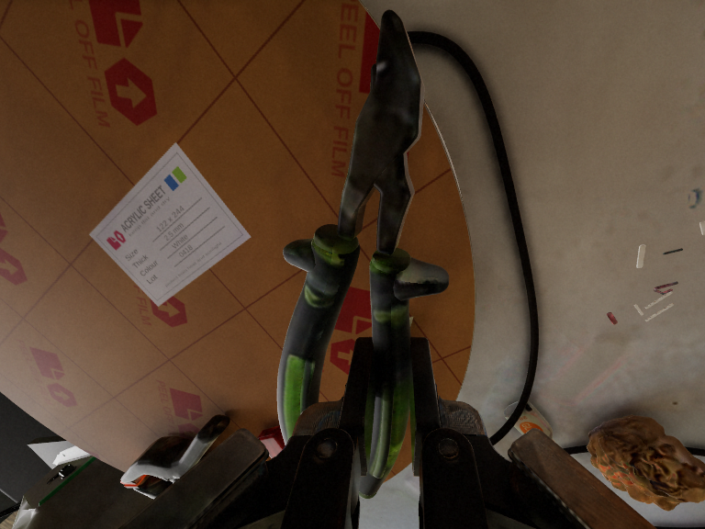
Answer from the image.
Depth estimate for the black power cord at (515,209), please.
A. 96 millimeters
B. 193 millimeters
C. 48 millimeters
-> B
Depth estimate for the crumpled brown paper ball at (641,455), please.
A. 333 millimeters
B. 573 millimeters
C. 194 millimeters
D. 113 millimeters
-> C
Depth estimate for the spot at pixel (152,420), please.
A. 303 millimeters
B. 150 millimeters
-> A
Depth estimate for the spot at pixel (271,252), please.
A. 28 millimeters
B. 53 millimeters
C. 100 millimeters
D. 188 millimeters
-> D
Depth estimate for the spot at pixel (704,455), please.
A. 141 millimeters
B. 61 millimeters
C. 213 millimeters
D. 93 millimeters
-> C
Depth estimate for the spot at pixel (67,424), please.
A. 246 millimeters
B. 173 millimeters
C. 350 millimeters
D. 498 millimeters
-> C
